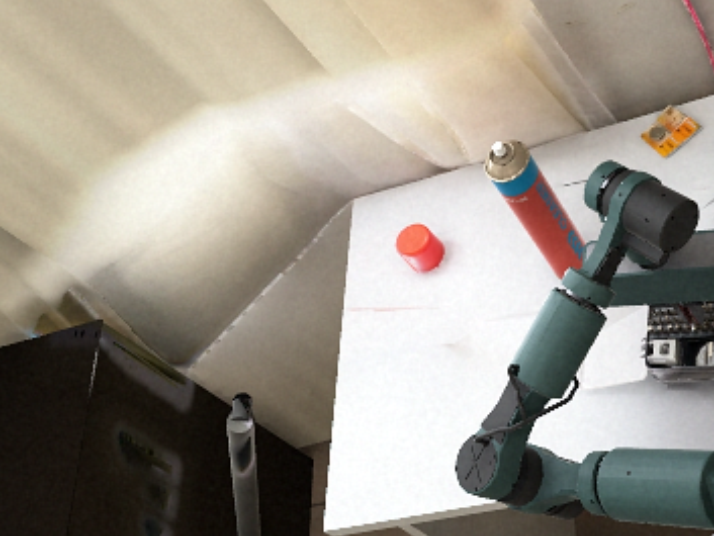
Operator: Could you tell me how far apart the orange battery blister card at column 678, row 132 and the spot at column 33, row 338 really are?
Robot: 1.18m.
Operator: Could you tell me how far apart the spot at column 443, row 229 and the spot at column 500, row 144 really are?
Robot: 0.35m.
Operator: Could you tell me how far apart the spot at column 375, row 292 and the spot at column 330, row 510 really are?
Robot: 0.31m.
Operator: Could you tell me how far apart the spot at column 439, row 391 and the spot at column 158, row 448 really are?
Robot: 0.73m.
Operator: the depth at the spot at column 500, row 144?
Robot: 1.35m.
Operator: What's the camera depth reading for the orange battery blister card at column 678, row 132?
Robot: 1.55m.
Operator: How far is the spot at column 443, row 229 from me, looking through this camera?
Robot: 1.68m.
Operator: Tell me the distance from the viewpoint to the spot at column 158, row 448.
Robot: 2.10m.
